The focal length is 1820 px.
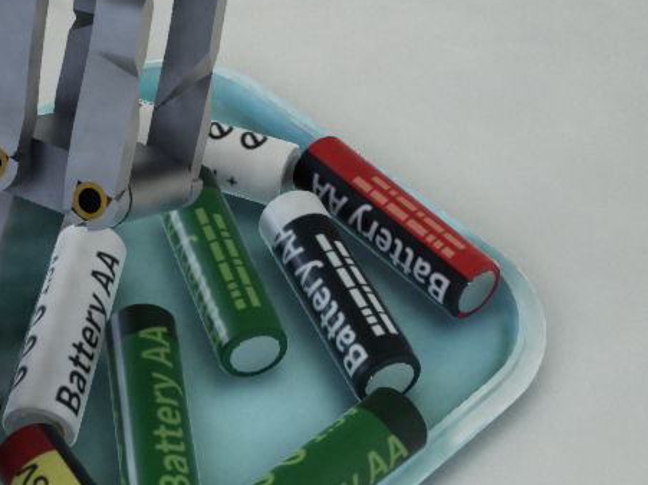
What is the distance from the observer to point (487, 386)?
0.346 m

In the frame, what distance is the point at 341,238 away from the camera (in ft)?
1.192

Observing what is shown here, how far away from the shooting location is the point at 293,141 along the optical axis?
1.309 ft

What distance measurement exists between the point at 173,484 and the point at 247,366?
3.9 cm

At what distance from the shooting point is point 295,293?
0.370 m

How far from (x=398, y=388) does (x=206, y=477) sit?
41 millimetres

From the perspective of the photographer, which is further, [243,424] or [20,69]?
[243,424]

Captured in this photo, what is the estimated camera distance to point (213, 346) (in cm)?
34.9

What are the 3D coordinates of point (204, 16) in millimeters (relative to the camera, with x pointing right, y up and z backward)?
(-20, 37, -299)

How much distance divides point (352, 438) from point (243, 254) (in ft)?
0.169

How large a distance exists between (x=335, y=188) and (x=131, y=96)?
0.338 ft

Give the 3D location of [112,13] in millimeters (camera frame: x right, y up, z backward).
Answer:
(-32, 35, -274)

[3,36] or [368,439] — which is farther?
[368,439]

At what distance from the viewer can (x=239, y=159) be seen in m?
0.378

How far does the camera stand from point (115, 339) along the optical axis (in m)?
0.343

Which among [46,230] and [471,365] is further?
[471,365]

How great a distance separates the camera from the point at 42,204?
28.8 centimetres
